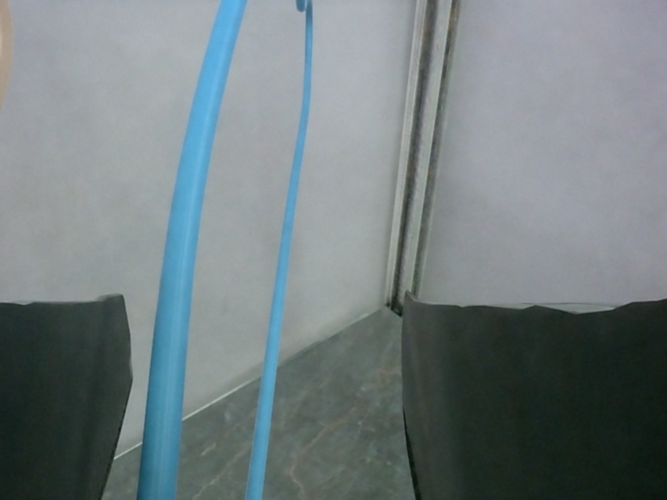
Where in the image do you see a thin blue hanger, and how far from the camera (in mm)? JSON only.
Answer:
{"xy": [183, 251], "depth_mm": 74}

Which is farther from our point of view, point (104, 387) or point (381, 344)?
point (381, 344)

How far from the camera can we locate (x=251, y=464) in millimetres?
156

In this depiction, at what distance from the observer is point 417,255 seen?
71.5 cm

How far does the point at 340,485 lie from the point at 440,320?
52.2cm

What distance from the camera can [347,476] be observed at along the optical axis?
55.7 cm

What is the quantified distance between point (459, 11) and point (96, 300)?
53.8 cm

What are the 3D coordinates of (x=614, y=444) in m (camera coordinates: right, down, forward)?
(0.013, 0.009, 0.030)

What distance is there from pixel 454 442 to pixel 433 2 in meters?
0.551

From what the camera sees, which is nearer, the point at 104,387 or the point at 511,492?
the point at 511,492

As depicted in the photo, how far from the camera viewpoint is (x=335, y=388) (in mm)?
632

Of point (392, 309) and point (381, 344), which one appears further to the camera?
point (392, 309)

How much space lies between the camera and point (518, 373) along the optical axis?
0.042m

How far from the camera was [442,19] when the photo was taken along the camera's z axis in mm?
548

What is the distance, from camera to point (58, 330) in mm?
64

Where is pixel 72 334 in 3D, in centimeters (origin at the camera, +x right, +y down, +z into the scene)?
(-2.7, 0.9, 6.8)

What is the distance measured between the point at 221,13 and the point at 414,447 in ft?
0.209

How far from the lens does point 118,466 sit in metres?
0.556
